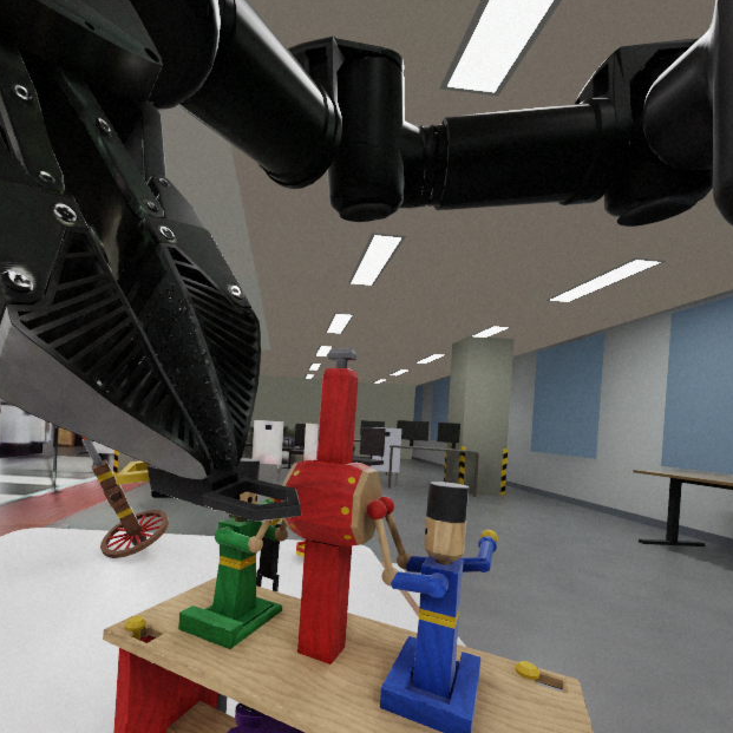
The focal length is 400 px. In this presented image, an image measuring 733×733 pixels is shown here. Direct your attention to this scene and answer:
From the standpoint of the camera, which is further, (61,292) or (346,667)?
(346,667)

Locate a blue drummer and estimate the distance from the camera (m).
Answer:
[434,686], 0.133 m

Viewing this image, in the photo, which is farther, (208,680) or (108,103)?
(108,103)

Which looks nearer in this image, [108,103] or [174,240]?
[174,240]

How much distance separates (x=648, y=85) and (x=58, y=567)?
840 mm

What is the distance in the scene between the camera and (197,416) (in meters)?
0.11

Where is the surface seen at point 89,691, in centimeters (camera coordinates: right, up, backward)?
(-20.8, -24.1, -22.7)

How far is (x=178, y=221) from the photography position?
12.7 centimetres

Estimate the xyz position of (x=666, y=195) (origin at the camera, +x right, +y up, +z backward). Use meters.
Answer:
(0.271, 0.148, -0.474)

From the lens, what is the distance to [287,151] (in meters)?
0.36

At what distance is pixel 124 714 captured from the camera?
5.41 inches

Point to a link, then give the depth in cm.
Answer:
(218,486), 9.6 cm

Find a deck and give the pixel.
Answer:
[523,724]

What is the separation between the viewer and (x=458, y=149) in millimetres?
457

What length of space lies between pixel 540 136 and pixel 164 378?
471 millimetres

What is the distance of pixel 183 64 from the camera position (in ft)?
0.76

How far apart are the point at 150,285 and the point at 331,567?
0.407 feet

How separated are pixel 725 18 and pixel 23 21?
45.2 cm

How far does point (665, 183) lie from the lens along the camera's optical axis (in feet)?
1.53

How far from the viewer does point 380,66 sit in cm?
41.7
